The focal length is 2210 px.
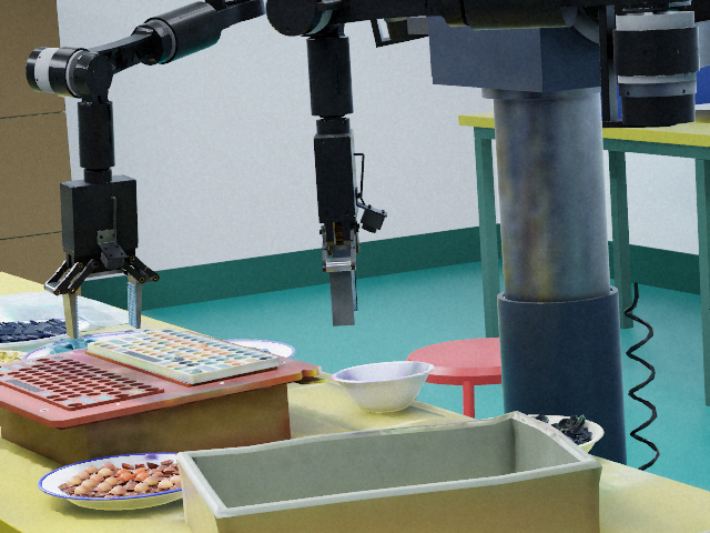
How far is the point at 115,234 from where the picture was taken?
2922mm

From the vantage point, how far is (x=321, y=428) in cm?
264.0

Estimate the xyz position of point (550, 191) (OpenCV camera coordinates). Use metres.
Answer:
(0.246, -0.094, 2.780)

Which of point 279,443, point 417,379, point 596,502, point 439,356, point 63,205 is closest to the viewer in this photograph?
point 596,502

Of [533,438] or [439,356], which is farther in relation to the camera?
[439,356]

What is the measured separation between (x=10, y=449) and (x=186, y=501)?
47.9 cm

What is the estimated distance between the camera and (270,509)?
2.00m

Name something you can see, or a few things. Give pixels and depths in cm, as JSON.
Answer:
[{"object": "red board", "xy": [67, 400], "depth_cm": 246.5}]

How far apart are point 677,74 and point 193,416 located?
698 millimetres

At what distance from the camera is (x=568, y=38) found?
2.66 metres

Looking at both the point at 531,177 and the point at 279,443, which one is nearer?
the point at 279,443

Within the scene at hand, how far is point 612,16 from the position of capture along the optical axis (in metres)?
2.26

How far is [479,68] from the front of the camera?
279.9 cm

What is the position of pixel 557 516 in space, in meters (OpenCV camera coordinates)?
(0.190, 0.234, 2.075)

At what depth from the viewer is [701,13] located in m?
2.40

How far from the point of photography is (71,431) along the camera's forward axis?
249.7 centimetres

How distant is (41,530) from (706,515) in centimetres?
66.9

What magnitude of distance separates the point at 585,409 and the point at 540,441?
57.6 centimetres
